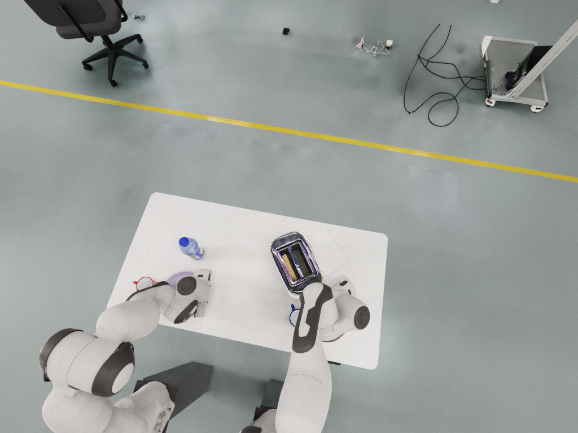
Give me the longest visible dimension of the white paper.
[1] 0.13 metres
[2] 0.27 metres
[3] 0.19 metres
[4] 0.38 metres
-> [3] 0.19 metres
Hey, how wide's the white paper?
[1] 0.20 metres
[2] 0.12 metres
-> [2] 0.12 metres
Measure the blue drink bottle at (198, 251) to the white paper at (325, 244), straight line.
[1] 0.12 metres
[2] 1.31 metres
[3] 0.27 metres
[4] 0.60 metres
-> [4] 0.60 metres
